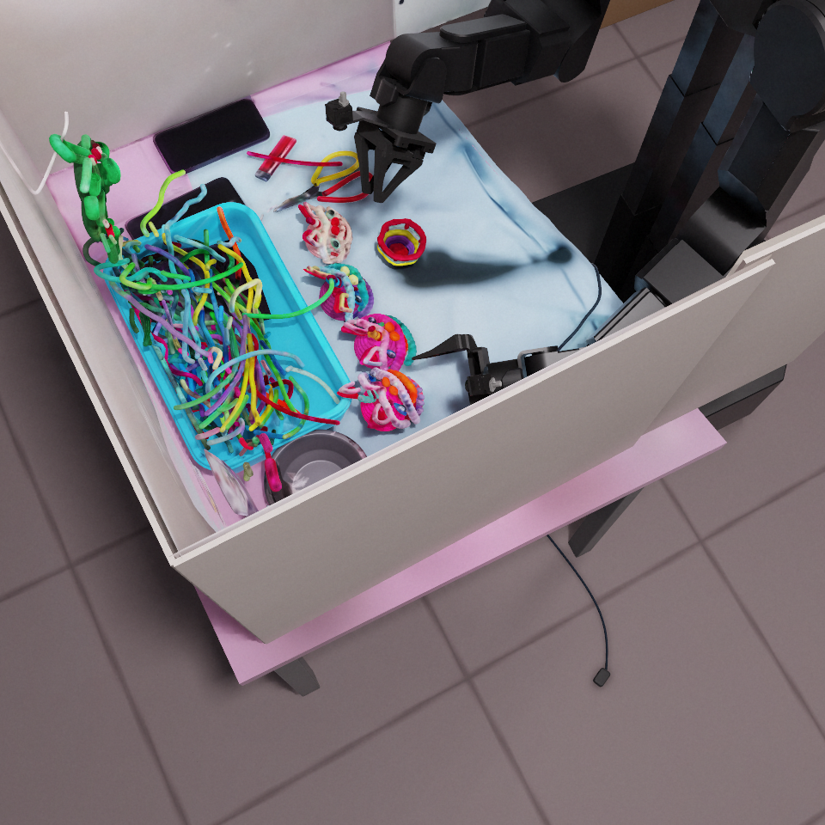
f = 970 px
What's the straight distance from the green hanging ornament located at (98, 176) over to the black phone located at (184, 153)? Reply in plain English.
Just about 22.2 in.

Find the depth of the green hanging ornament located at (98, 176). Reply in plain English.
Somewhere near 38.8 in.

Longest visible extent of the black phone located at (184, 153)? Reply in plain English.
Around 6.6 in, longest side.

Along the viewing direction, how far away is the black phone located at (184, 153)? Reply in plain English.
59.7 in, roughly.

